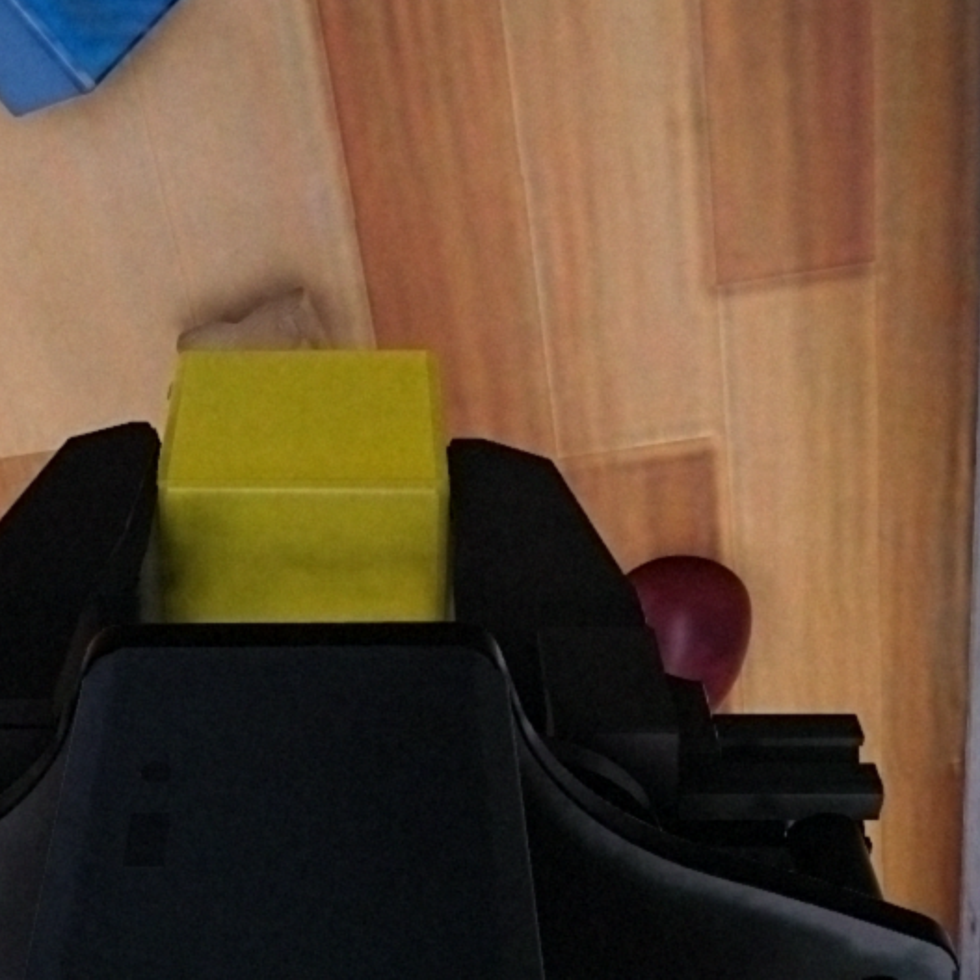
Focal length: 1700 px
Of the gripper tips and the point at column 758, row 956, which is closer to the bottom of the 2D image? the point at column 758, row 956
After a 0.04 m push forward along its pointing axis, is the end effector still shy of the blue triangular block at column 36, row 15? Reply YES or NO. YES
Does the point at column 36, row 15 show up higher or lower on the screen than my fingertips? higher
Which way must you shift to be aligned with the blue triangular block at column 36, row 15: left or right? left
